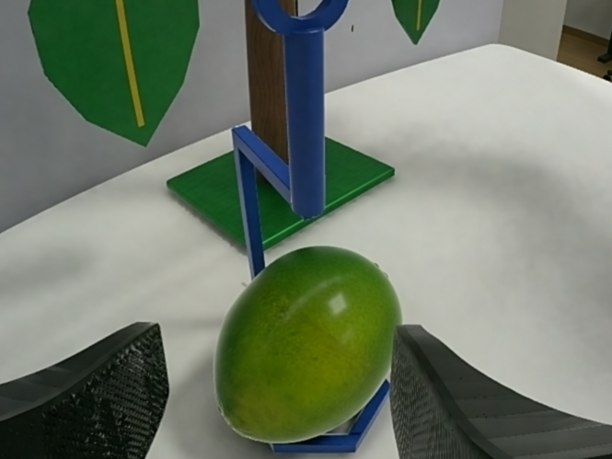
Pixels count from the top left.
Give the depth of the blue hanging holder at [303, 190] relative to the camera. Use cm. Approx. 13.3 cm.
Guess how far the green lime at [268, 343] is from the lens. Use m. Approx. 0.155 m.
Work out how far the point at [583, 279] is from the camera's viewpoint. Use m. Approx. 0.256 m.
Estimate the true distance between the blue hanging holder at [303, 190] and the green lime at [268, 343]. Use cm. Approx. 5.5 cm.
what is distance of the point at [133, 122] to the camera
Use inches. Approx. 8.4 in.
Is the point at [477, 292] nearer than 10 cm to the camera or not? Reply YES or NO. NO.
